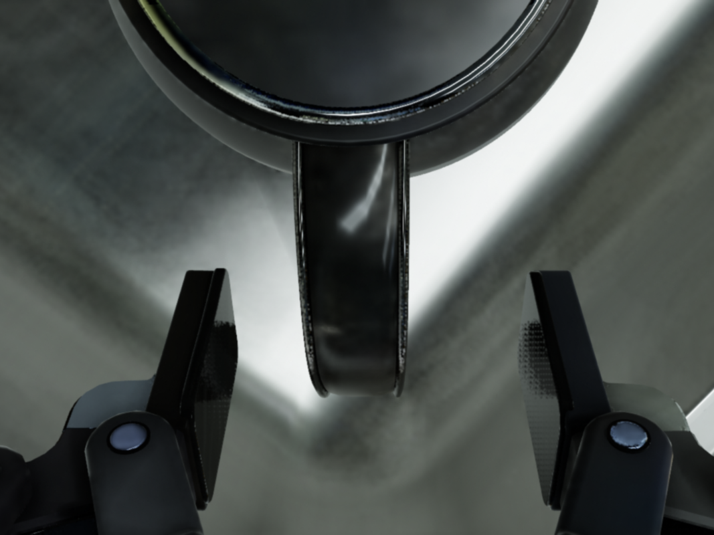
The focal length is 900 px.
Question: How far away does the spot at column 574, row 108 sit from the point where this was shot? In millimetres, please. Just the number.
Answer: 343

Question: How much distance separates the camera from the spot at column 496, row 450? In millimetres, please. Just the number.
Answer: 318

Question: Is it the spot at column 635, row 330 or the spot at column 373, row 345 that's closer to the camera?
Answer: spot at column 373, row 345

Question: How far does the spot at column 97, row 78 lie from the point of view of this shot? In millimetres, please. Just the number.
Answer: 341

Question: What is the distance between the camera and the spot at column 198, row 219? In millimetres, please. Just the number.
Answer: 356

Question: What's the z-distance of the spot at column 567, row 198 from the camera? In millimetres, please. Just the number.
Answer: 348

